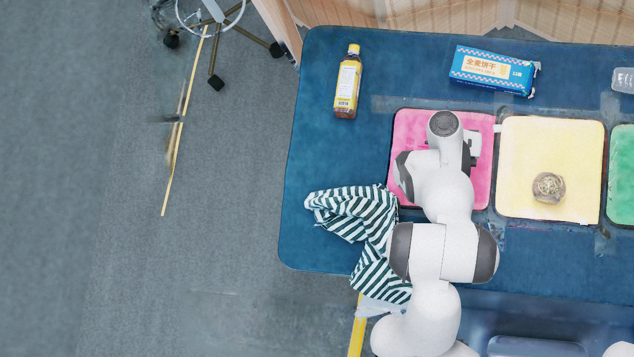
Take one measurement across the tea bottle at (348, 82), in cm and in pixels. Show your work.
Physical size ≈ 19.8 cm
Opposite edges: (343, 117), (353, 49)
Size in pixels = √((353 − 343)² + (117 − 49)²) = 69 px
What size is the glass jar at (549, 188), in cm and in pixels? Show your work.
Physical size ≈ 9.4 cm
Opposite edges: (530, 188), (567, 188)
Size in pixels = 567 − 530 = 37 px
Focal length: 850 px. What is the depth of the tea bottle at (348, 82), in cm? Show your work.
Distance from the camera = focal length × physical size ÷ size in pixels = 850 × 19.8 ÷ 69 = 243.9 cm
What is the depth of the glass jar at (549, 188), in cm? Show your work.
Distance from the camera = focal length × physical size ÷ size in pixels = 850 × 9.4 ÷ 37 = 215.9 cm
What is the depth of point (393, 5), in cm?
254.1
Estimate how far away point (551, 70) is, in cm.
236.4
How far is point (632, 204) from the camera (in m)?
2.231
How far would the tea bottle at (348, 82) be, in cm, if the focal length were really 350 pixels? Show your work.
Distance from the camera = focal length × physical size ÷ size in pixels = 350 × 19.8 ÷ 69 = 100.4 cm
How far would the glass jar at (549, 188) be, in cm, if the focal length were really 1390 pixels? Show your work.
Distance from the camera = focal length × physical size ÷ size in pixels = 1390 × 9.4 ÷ 37 = 353.1 cm
